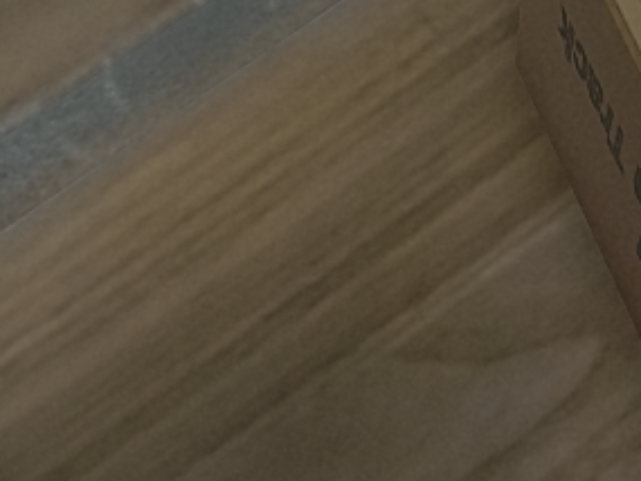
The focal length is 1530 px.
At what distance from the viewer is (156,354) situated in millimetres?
294

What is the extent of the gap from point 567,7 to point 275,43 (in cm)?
7.6

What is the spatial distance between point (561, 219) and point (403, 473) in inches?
2.38

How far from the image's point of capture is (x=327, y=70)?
12.51 inches

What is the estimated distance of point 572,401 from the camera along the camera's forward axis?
11.19 inches

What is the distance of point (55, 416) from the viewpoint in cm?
29.0

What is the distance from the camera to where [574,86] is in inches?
10.89

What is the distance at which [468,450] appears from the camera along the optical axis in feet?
0.924

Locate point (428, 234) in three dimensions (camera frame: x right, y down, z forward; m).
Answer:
(0.021, -0.001, 0.301)

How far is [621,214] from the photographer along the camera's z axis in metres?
0.273

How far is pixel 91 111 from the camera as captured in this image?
1.040 ft

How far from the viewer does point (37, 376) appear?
294mm

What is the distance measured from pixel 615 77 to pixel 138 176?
0.104m

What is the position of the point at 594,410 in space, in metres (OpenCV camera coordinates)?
(0.051, 0.032, 0.283)

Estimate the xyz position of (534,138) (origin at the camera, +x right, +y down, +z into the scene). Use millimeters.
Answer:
(43, -21, 308)

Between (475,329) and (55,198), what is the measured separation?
88mm
